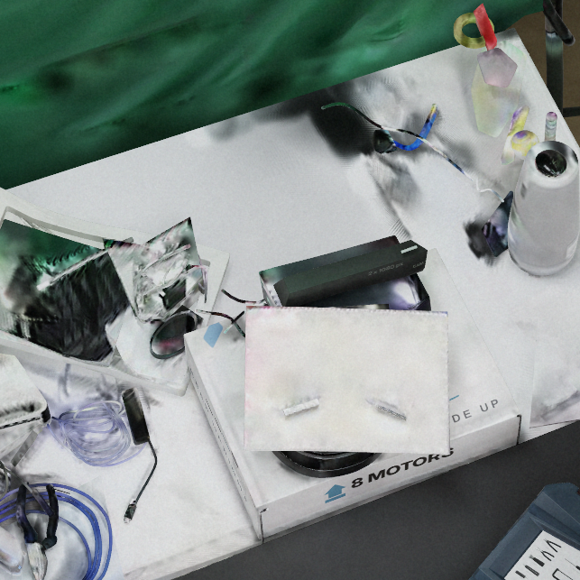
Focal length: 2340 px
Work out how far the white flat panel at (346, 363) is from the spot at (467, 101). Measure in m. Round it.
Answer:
0.7 meters
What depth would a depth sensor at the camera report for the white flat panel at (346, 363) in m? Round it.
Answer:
3.5 meters
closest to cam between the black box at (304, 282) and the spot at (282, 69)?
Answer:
the black box at (304, 282)
